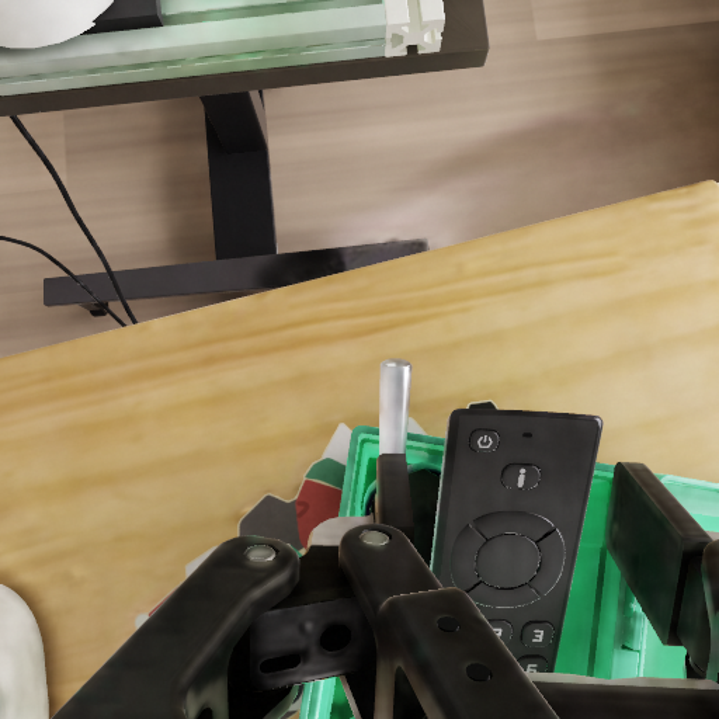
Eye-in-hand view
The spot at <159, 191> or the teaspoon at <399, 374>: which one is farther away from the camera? the spot at <159, 191>
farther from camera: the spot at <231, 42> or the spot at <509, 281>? the spot at <231, 42>
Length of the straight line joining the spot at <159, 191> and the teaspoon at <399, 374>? 118.5 cm
